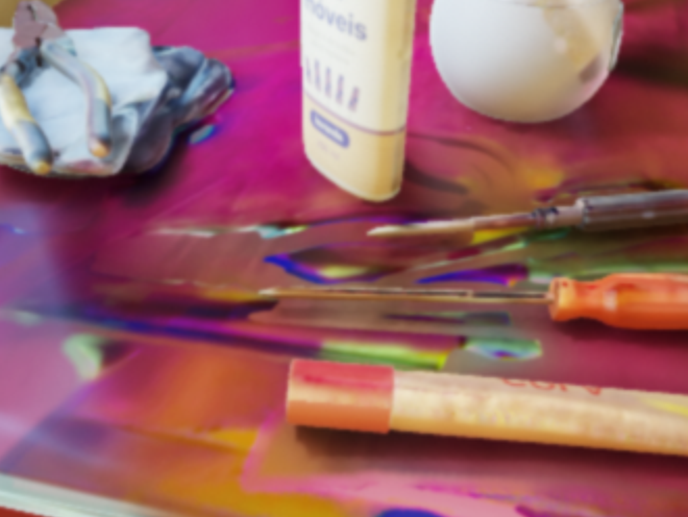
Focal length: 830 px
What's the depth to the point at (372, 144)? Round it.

0.37 m

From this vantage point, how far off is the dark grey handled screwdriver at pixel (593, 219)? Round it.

0.36 m

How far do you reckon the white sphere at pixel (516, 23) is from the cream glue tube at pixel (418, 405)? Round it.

0.23 m

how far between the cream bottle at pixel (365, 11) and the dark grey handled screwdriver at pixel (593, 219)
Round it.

0.13 m

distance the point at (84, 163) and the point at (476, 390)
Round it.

0.20 m

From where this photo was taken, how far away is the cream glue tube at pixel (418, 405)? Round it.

0.27 m

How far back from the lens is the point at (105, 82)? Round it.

0.40 m

